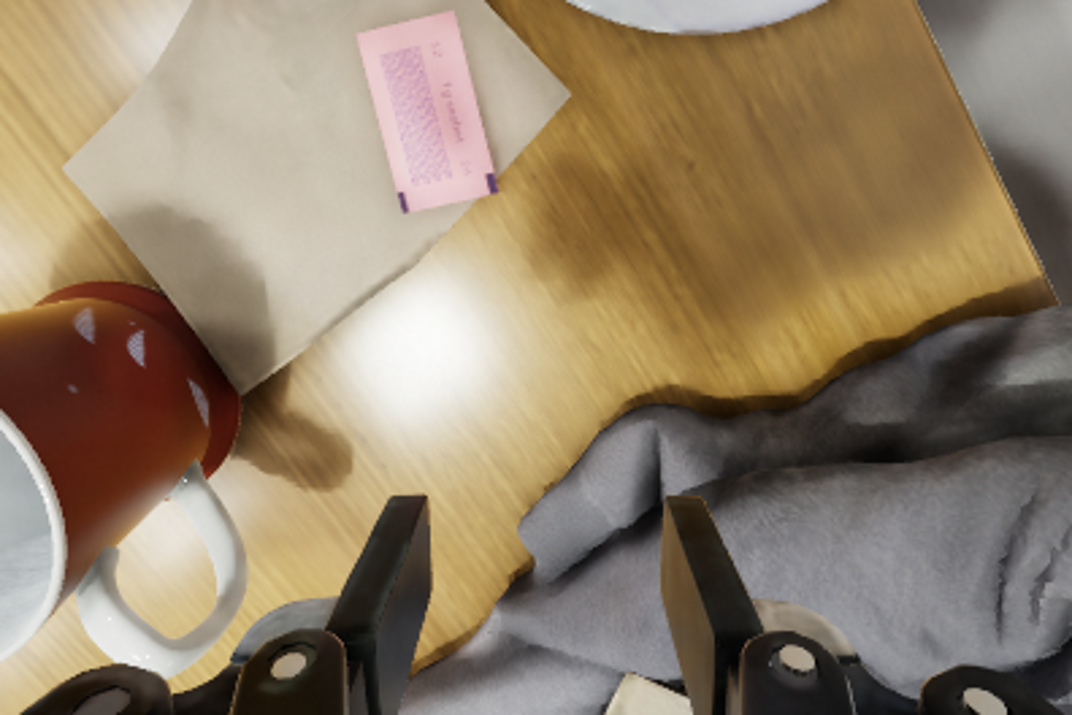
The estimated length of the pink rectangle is 6.0 cm.
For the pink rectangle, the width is 3.4 cm.
